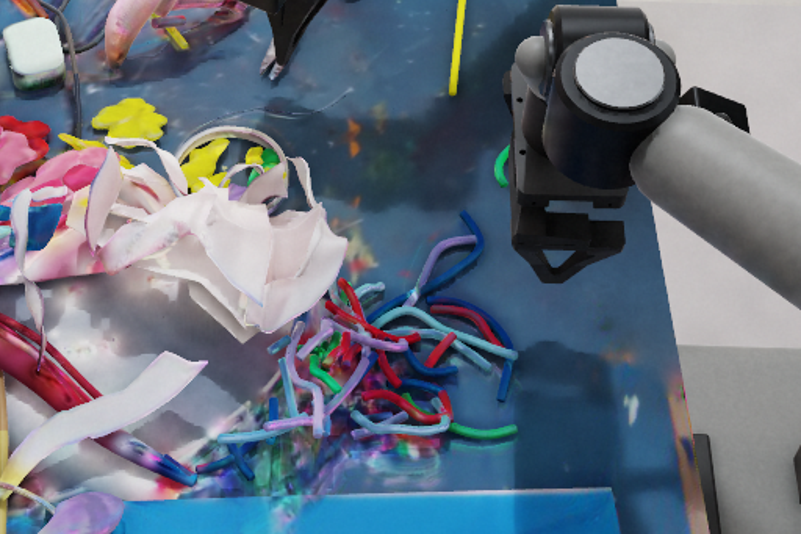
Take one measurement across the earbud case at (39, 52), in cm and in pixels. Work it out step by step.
True size ~ 4.2 cm
Edge pixels: (9, 60), (60, 47)
Apparent size = sqrt((60 - 9)**2 + (60 - 47)**2) = 53 px
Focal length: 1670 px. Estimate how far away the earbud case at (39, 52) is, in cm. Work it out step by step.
Depth = focal length * true size / apparent size = 1670 * 4.2 / 53 = 132.3 cm
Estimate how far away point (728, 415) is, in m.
1.91
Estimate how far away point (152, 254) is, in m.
1.17
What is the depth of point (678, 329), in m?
2.19
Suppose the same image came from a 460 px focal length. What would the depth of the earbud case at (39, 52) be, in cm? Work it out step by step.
Depth = focal length * true size / apparent size = 460 * 4.2 / 53 = 36.5 cm
